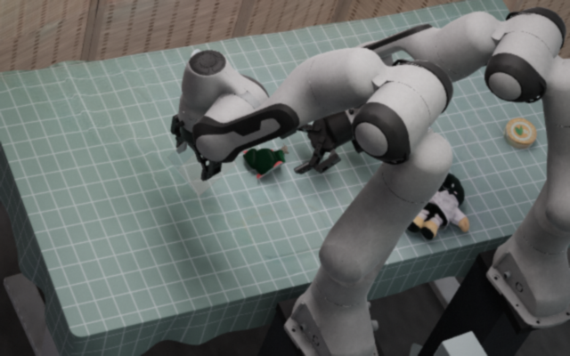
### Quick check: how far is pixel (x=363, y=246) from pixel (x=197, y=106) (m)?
0.43

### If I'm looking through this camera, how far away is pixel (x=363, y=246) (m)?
2.62

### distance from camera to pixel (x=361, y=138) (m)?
2.43

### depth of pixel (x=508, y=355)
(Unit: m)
3.41

